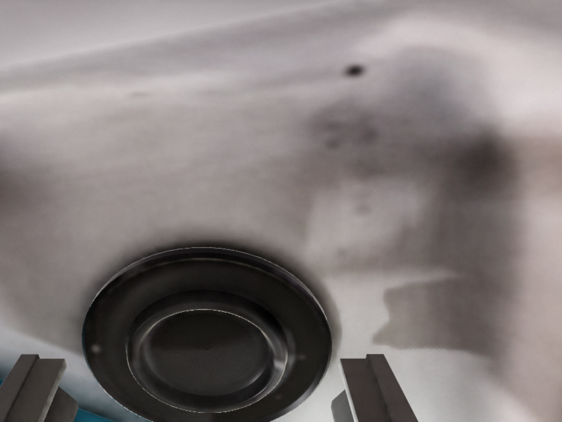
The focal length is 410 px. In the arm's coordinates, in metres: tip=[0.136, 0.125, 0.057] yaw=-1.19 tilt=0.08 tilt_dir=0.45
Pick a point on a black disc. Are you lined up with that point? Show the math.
Black disc: at (218, 344)
Going straight down, the gripper lands at: (206, 337)
Offset right in the picture: about 0.004 m
Offset up in the picture: about -0.004 m
Picture right, in the arm's axes = (cos(yaw), sin(yaw)) = (cos(-1.19), sin(-1.19)) = (0.372, -0.928)
Picture up, in the arm's axes = (-sin(yaw), cos(yaw)) = (0.928, 0.372)
Move = offset right * picture right + offset up * picture up = 0.004 * (0.372, -0.928) + (-0.004) * (0.928, 0.372) = (-0.002, -0.005) m
Goal = tip + move = (0.136, 0.125) + (-0.002, -0.005) = (0.134, 0.120) m
Distance to move = sqrt((-0.002)^2 + (-0.005)^2) = 0.005 m
Lined up (within 0.02 m)? 0.005 < 0.02, so yes
